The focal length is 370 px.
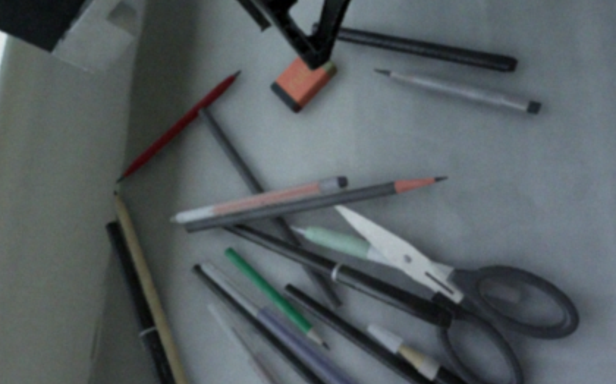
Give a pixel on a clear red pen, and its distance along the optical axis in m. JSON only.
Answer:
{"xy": [288, 194], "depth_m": 0.233}

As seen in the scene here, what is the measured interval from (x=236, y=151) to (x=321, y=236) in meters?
0.09

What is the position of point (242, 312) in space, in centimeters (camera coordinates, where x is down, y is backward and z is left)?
(7.6, -23.9, 4.1)

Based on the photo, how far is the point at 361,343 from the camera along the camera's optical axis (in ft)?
0.68

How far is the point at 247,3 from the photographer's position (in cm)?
21.8

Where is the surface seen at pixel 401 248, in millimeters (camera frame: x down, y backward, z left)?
(31, -201, -51)

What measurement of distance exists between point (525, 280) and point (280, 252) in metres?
0.13

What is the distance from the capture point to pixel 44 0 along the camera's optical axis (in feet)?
0.43

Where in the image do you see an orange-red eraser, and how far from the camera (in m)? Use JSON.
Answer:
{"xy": [305, 81], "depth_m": 0.256}

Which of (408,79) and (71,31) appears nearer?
(71,31)

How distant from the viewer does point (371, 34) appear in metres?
0.25

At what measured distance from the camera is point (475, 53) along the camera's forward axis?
0.716 feet

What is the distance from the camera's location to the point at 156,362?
0.814 ft

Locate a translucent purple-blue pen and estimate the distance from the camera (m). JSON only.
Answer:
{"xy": [226, 282], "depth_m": 0.245}

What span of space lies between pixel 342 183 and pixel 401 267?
0.06 meters

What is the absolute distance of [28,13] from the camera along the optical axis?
13.1 cm

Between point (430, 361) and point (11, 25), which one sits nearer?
point (11, 25)

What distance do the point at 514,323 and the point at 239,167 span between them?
7.44 inches

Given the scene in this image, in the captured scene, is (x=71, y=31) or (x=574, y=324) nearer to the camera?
(x=71, y=31)

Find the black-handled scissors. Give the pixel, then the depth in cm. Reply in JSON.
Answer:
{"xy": [458, 277], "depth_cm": 18.7}

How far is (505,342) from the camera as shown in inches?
6.95
